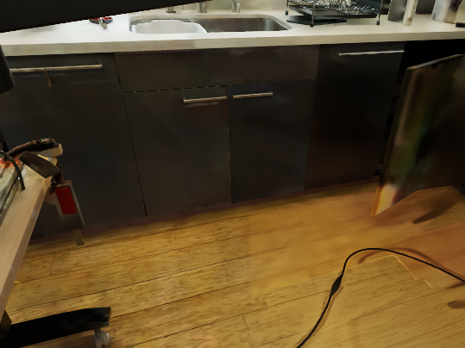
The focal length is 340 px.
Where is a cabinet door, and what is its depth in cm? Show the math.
Position in the image: (197, 155)
Edges: (134, 155), (229, 148)
Apparent size = sqrt((229 - 134)^2 + (155 - 148)^2) = 95 px
Actual size: about 40.0 cm
Depth = focal length * actual size / apparent size = 340 * 40.0 / 95 = 143.2 cm
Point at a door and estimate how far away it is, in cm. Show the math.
Position in the image: (271, 133)
Edges: (228, 142), (308, 140)
Apparent size = sqrt((308 - 228)^2 + (142 - 140)^2) = 80 px
Actual size: about 39.7 cm
Depth = focal length * actual size / apparent size = 340 * 39.7 / 80 = 168.7 cm
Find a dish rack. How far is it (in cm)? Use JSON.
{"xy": [367, 0], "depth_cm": 170.4}
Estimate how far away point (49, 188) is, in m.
0.795
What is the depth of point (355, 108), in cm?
167.7
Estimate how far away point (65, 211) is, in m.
0.831
